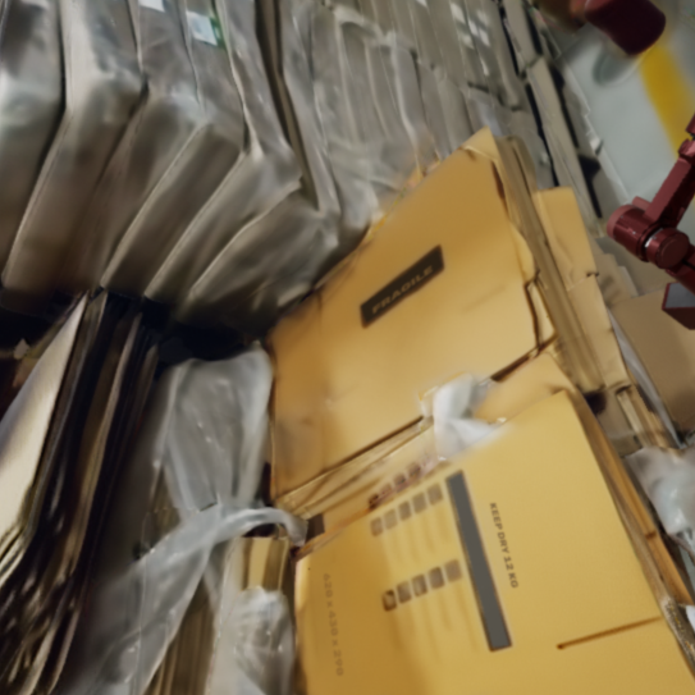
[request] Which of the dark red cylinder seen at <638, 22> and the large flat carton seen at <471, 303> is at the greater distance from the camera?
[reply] the dark red cylinder
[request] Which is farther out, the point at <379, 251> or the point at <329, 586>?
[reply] the point at <379, 251>
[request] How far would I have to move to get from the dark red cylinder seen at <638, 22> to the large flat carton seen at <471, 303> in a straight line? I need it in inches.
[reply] 61.7 in
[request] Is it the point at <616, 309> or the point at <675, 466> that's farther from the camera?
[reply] the point at <616, 309>
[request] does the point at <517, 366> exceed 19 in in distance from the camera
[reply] yep
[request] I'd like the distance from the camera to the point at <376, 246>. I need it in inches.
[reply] 55.2 in
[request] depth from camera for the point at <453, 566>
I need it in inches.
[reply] 37.9 in
